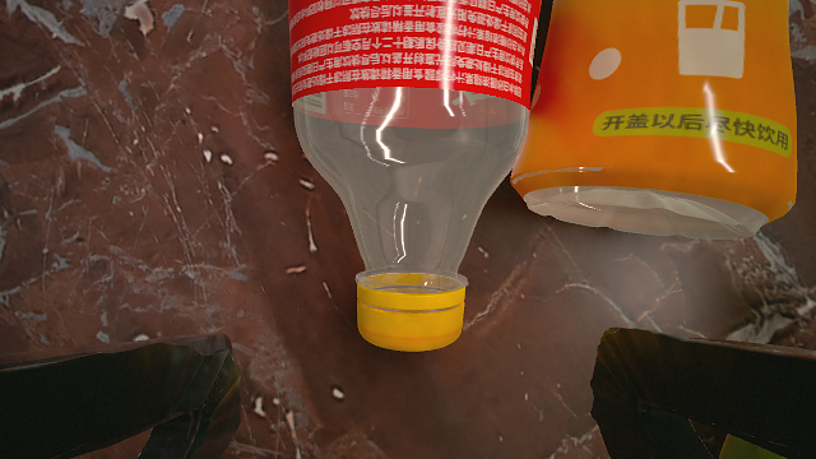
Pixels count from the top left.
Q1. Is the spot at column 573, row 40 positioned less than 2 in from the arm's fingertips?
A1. No

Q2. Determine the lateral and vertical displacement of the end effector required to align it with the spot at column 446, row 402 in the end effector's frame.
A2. Right by 0.4 in / down by 1.7 in

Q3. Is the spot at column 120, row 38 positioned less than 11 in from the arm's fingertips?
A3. Yes

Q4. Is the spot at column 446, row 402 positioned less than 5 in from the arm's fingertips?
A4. Yes

